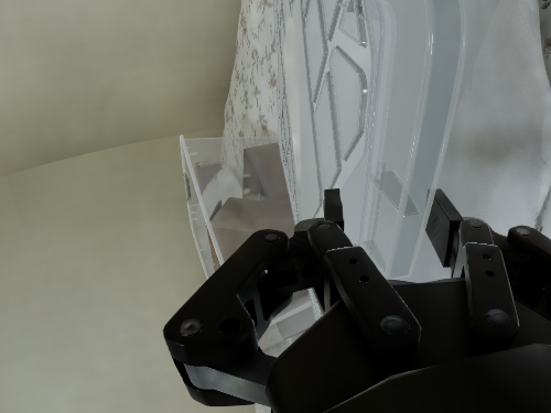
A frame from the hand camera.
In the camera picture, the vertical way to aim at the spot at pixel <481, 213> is down.
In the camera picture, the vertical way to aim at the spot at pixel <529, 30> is up.
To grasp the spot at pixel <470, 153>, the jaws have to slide right.
